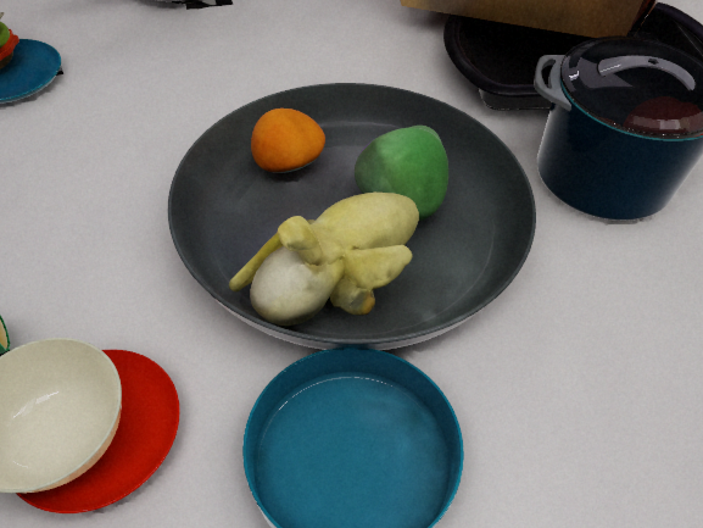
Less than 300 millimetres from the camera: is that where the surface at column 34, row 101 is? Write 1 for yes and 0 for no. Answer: 0
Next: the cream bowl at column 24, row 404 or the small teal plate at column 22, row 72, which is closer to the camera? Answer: cream bowl
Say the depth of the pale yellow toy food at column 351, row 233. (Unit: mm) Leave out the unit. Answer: 354
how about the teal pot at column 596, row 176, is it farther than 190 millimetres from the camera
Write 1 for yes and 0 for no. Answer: 1
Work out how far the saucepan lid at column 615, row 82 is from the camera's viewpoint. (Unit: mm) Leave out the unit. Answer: 410
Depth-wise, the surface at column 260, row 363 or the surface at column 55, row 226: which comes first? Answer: surface at column 260, row 363
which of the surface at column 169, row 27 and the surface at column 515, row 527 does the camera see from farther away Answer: surface at column 169, row 27
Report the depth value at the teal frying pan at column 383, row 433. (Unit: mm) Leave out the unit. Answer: 334
